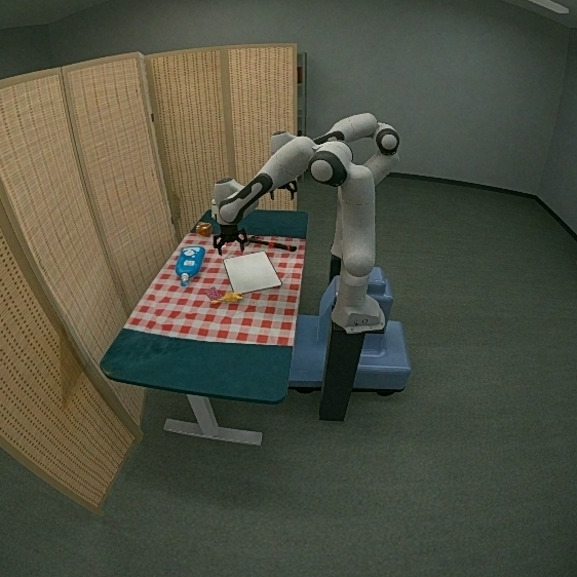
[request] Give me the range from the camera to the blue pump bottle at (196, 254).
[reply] 1.65 m.
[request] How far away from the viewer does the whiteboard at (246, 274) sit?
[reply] 1.61 m.
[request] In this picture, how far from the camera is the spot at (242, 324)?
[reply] 1.35 m.
